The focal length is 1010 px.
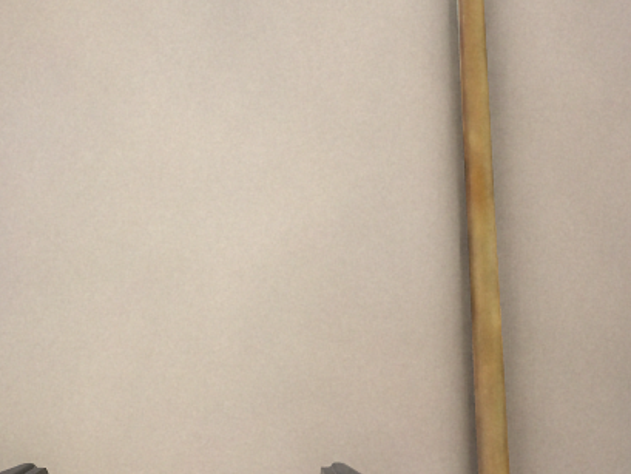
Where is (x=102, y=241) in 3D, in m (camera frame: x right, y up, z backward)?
(-0.036, -0.001, -0.167)

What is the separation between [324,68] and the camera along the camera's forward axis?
0.583 feet

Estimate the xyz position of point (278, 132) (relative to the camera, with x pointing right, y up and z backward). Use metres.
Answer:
(-0.006, 0.018, -0.175)

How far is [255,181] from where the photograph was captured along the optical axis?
17.2cm

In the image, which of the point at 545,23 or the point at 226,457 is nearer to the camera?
the point at 226,457

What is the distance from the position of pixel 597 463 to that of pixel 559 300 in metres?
0.03

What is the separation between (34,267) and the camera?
0.541ft

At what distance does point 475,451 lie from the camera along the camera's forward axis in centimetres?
17.0

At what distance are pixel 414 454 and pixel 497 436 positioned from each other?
0.01 m

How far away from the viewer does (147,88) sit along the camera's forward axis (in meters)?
0.17

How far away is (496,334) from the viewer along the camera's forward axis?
169 mm

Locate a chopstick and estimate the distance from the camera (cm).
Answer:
(489, 434), 16.6 cm

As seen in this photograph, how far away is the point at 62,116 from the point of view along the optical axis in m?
0.17

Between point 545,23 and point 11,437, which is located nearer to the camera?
point 11,437

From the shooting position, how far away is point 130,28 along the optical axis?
17.4 cm
